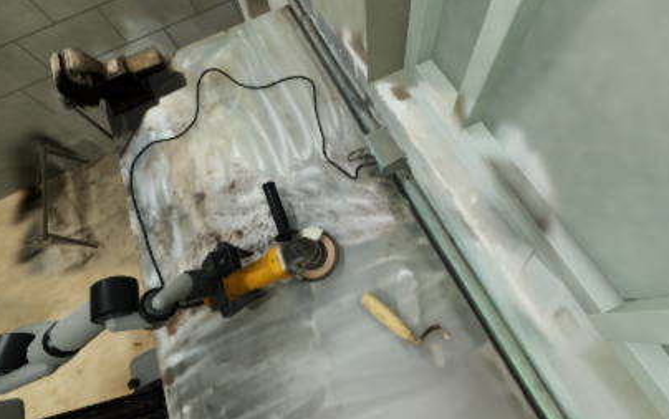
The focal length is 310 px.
closest to cam between the yellow angle grinder at (280, 262) and pixel (136, 360)?
yellow angle grinder at (280, 262)
Taking depth into account, what's the distance between pixel (418, 232) and the electrical outlet box at (388, 146)? Answer in m. Round it. Number only.
0.21
Who's closer to the camera, the electrical outlet box at (388, 146) or the bench vice at (133, 93)?
electrical outlet box
